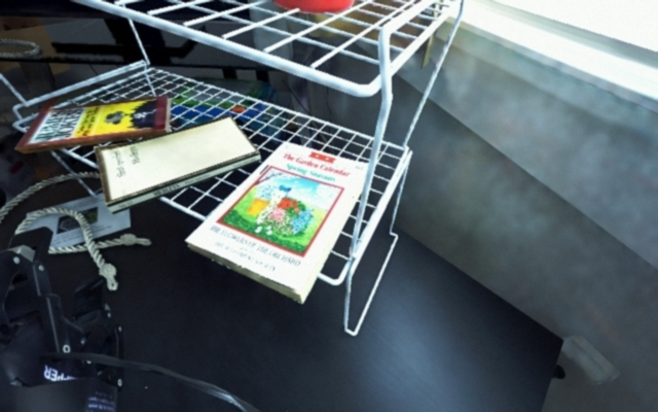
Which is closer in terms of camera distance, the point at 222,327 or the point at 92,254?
the point at 222,327

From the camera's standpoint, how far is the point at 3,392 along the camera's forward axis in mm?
139

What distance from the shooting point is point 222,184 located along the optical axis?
0.606m

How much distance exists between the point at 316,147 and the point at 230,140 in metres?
1.109

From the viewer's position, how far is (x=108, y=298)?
16.80 inches

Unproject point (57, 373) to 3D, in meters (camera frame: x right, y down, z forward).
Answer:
(-0.174, 0.107, 0.171)

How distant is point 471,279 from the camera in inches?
18.57

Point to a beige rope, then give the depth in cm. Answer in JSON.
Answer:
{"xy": [104, 268], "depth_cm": 44.1}

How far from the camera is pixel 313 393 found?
1.158 feet

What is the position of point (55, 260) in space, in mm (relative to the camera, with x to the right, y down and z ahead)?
(-478, 94, 467)

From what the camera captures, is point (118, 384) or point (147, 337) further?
point (147, 337)

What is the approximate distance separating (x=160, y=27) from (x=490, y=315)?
20.89 inches

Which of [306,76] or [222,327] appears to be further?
[222,327]

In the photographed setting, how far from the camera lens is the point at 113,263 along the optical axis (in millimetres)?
467

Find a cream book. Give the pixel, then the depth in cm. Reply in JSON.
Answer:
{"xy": [173, 165], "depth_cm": 33.6}

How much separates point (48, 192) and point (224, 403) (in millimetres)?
590

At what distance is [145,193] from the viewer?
306 mm

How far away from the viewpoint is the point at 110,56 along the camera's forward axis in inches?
32.83

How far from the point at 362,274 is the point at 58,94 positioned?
0.585 metres

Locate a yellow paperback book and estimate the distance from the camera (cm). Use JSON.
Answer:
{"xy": [152, 121], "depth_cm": 40.4}

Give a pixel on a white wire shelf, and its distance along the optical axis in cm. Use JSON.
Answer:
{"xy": [324, 77], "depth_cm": 12.7}
